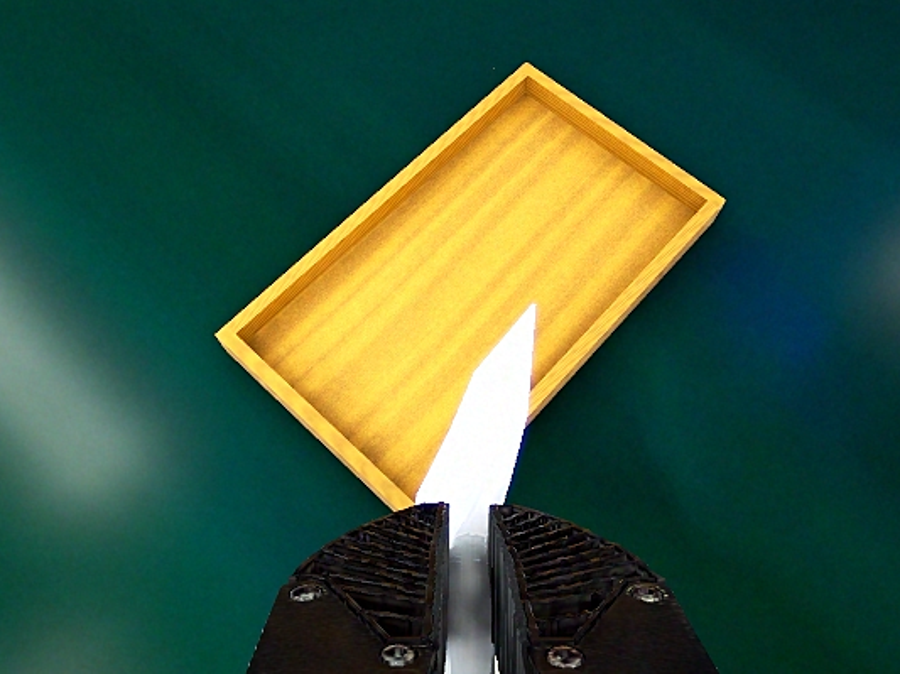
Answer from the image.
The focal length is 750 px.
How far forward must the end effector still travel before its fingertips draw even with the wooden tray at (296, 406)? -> 23.7 cm in the pointing direction.
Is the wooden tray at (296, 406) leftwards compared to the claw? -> Yep
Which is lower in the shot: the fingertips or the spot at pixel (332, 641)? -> The spot at pixel (332, 641) is lower in the shot.
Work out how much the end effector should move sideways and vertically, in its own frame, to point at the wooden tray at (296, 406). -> Shift 8.7 cm to the left and 1.4 cm down.
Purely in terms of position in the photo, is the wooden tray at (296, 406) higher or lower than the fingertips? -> The wooden tray at (296, 406) is higher in the photo.
